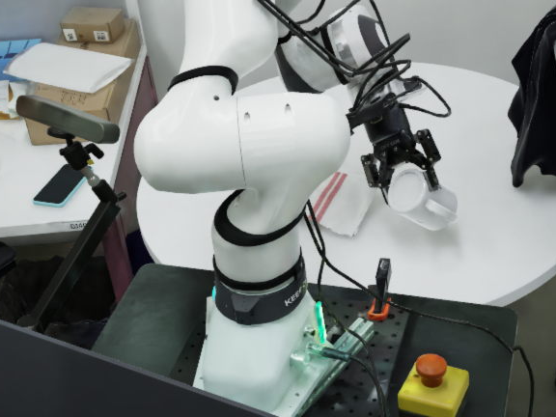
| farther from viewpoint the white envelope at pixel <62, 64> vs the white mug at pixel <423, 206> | the white envelope |
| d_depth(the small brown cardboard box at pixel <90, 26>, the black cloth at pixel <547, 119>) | 64 centimetres |
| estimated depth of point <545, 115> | 178 centimetres |
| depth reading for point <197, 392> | 91 centimetres |
